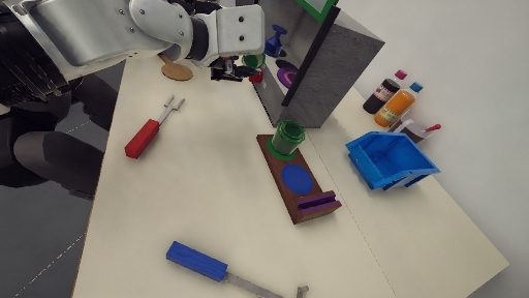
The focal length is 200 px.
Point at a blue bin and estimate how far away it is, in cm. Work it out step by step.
Pixel: (378, 158)
Edges: (378, 131), (406, 187)
Span in pixels = sqrt((406 - 378)^2 + (187 - 131)^2) = 63 px
True span ≈ 16.1 cm
Distance = focal length * true span / span in pixels = 200 * 16.1 / 63 = 51.1 cm
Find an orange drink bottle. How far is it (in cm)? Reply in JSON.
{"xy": [407, 99], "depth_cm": 60.0}
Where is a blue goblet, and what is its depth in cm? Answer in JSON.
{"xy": [272, 50], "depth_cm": 51.4}
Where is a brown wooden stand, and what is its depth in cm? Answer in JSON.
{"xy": [294, 177], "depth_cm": 37.2}
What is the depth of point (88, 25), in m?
0.15
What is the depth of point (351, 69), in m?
0.40
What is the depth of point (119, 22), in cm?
17.2
